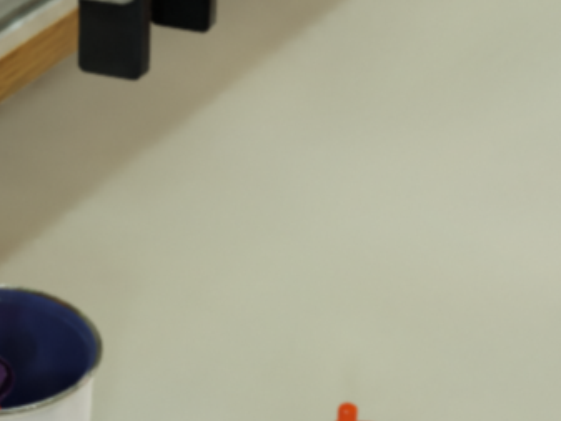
Need depth of pixel 323,263 from the camera. Give it in m. approximately 1.23 meters
Estimate depth: pixel 435,233. Give it in m. approximately 1.26 meters
From where this photo was taken, how far away is pixel 510,175, in m? approximately 1.32 meters
Is pixel 258,413 more distant from the camera than 0.5 meters? Write 1 for yes and 0 for no. 1
Looking at this photo, what's the depth of pixel 317,331, in m? approximately 1.17 meters
